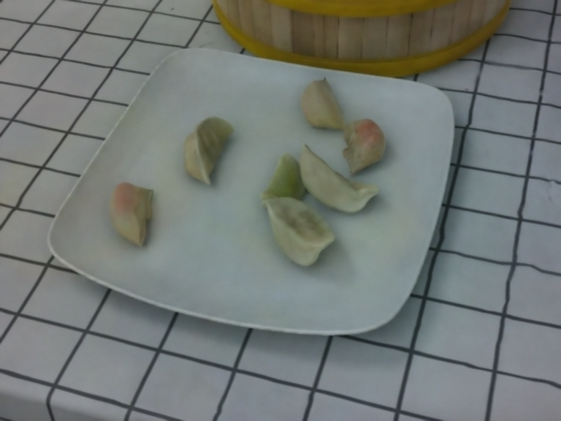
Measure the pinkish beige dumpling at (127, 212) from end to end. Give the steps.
Real size ≈ 2.8 cm
Endpoints: (108, 207), (150, 218)
Size in pixels = √((150 − 108)² + (218 − 207)²) = 43 px
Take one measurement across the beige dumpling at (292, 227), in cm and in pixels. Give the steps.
Real size ≈ 3.4 cm
Endpoints: (277, 244), (313, 207)
Size in pixels = √((313 − 277)² + (244 − 207)²) = 52 px
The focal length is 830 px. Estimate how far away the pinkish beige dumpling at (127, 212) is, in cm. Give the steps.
Depth = focal length × real size ÷ size in pixels = 830 × 2.8 ÷ 43 = 54.0 cm
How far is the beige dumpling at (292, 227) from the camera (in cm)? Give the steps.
Depth = focal length × real size ÷ size in pixels = 830 × 3.4 ÷ 52 = 54.3 cm
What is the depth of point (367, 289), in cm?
49.7
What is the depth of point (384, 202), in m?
0.548
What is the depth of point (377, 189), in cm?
53.2
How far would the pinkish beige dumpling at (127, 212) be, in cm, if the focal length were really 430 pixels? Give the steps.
Depth = focal length × real size ÷ size in pixels = 430 × 2.8 ÷ 43 = 28.0 cm
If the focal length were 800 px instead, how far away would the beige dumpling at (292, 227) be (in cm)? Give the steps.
Depth = focal length × real size ÷ size in pixels = 800 × 3.4 ÷ 52 = 52.3 cm
